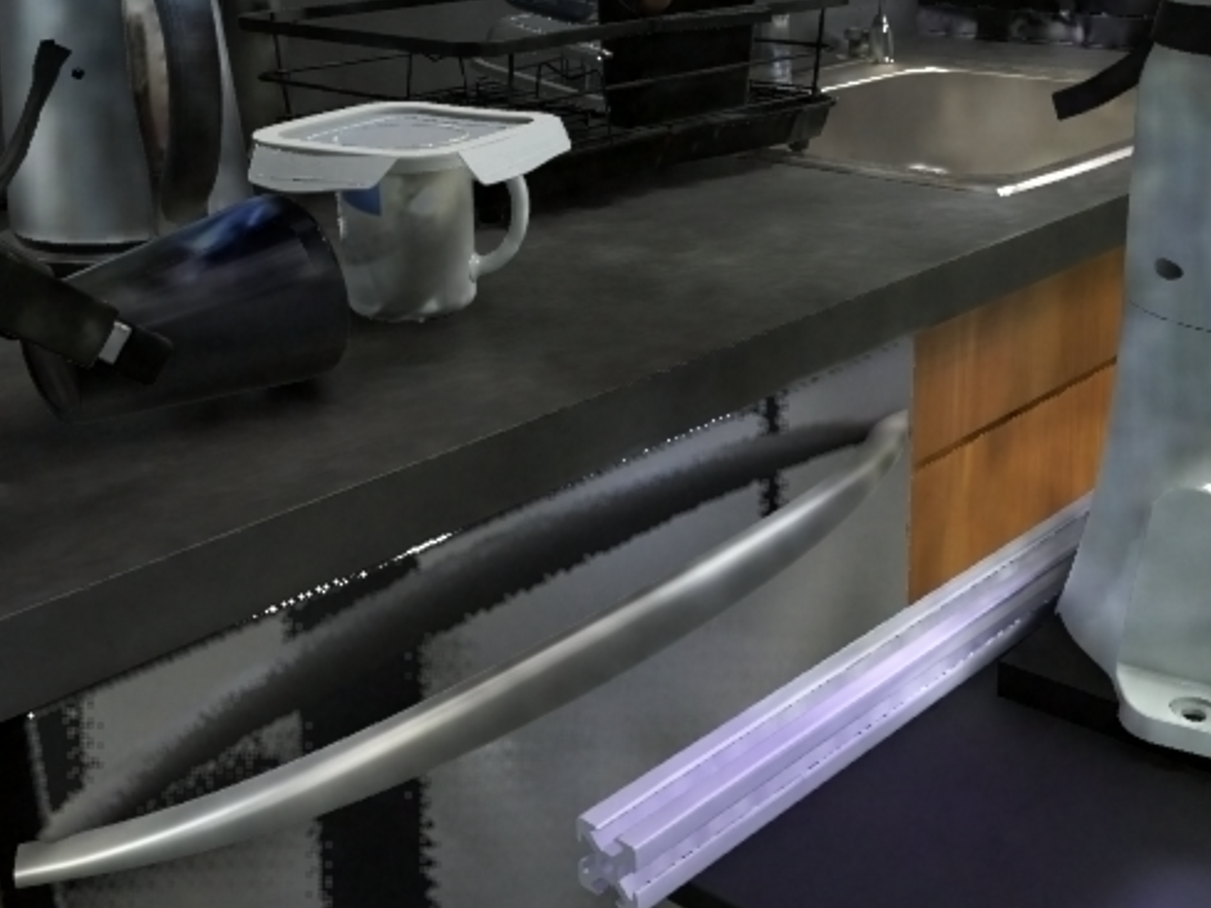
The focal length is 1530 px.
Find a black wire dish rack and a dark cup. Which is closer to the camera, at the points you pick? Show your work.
Black wire dish rack: pixel (807, 3), depth ≈ 117.2 cm
Dark cup: pixel (284, 291), depth ≈ 69.1 cm
Comparison: 69.1 < 117.2
Closer: dark cup
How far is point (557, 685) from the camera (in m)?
0.653
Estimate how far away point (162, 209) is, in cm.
92.3
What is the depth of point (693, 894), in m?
0.487
